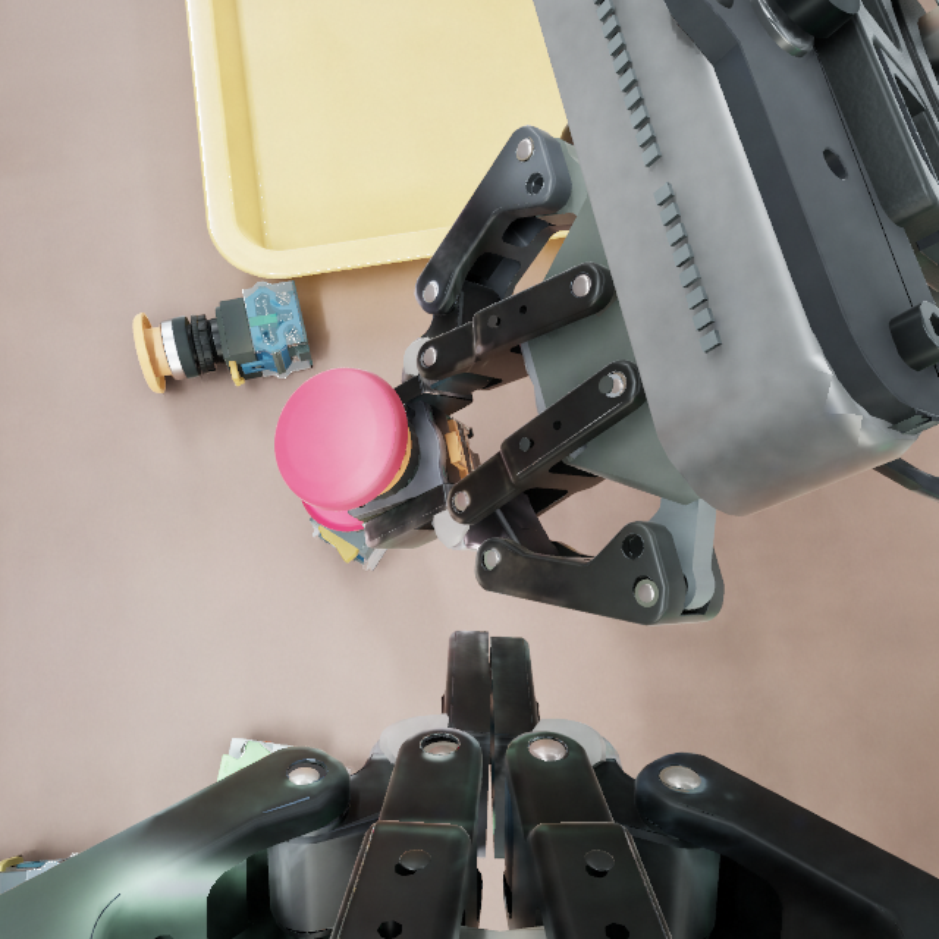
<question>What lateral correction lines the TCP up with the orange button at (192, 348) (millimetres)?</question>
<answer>Left: 135 millimetres</answer>
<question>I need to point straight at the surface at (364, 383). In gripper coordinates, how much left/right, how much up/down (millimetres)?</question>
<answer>Left: 32 millimetres and up: 48 millimetres</answer>
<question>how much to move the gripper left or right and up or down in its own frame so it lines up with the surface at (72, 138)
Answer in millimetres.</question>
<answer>Left: 221 millimetres and up: 137 millimetres</answer>
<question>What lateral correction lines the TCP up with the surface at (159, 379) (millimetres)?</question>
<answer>Left: 158 millimetres</answer>
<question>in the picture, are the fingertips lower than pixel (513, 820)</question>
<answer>No</answer>
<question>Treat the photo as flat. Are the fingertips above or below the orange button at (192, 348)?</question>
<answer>Below</answer>
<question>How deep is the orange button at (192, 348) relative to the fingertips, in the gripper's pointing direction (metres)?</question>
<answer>About 0.264 metres</answer>
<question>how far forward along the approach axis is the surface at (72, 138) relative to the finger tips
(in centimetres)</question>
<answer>About 36.0 centimetres</answer>
